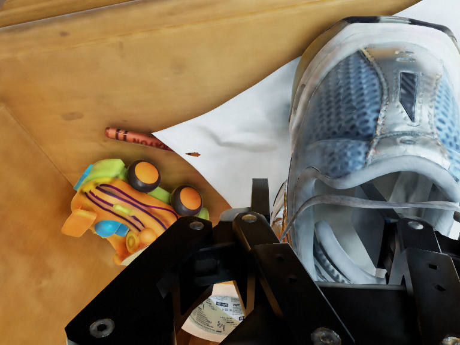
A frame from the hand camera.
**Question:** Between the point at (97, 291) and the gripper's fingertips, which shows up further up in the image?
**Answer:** The gripper's fingertips

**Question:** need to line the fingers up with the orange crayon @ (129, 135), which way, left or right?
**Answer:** Left

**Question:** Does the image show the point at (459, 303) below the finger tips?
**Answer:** Yes

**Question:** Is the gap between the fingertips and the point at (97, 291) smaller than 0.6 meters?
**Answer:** Yes

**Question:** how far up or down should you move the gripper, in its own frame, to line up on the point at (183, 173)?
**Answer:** Down 0.041 meters

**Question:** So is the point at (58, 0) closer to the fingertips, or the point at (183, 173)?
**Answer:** The point at (183, 173)

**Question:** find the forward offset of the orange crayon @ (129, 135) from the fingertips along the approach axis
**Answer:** 0.107 meters

